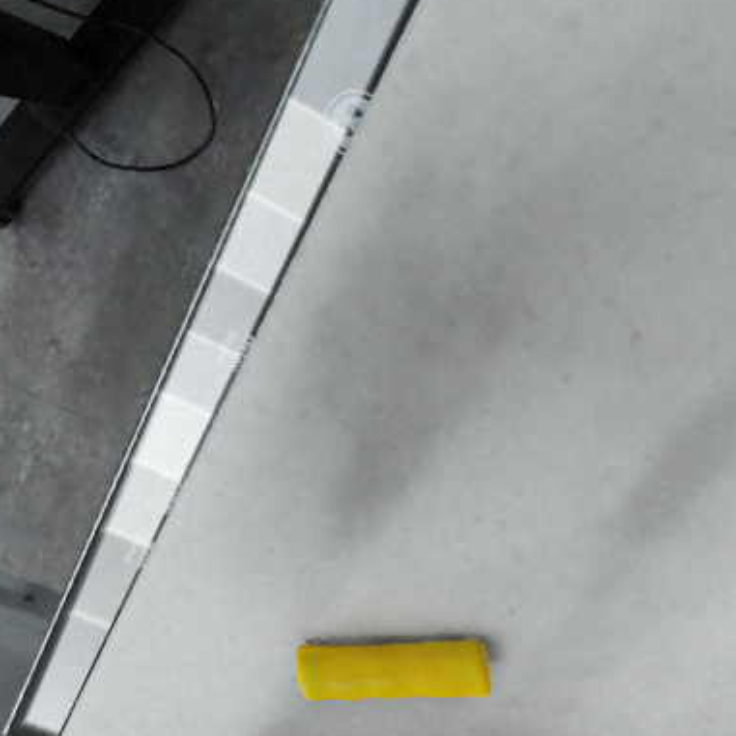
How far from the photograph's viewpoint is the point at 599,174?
114mm

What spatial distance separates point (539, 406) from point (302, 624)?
0.09 m

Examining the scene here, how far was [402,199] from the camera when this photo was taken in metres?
0.12

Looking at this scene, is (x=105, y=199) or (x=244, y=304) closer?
(x=244, y=304)

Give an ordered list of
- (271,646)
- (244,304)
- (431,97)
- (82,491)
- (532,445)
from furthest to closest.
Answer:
(82,491) > (244,304) > (271,646) > (532,445) > (431,97)

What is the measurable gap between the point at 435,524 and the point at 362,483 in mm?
24

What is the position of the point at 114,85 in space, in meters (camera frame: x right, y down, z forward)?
(-0.413, -0.460, 0.892)

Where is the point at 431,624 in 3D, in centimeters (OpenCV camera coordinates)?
(1.9, 7.5, 15.6)

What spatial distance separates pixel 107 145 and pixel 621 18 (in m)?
1.00

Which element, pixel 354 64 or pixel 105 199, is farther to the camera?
pixel 105 199

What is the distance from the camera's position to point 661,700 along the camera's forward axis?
16.6cm

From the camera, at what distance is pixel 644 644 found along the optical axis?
0.16 metres

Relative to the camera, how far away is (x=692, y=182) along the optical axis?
115mm

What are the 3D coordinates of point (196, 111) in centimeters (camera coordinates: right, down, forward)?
(-28.5, -42.7, 90.4)

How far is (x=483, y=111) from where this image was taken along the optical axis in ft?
0.36

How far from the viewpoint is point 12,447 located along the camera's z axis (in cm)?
111.5

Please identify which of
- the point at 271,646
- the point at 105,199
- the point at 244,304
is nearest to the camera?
the point at 271,646

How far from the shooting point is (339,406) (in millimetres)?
133

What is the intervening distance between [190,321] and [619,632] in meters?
0.17

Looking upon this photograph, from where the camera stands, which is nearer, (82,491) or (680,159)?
(680,159)

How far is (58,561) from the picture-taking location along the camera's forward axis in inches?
47.63

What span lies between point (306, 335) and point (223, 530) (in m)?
0.06

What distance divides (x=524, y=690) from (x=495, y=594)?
40 mm
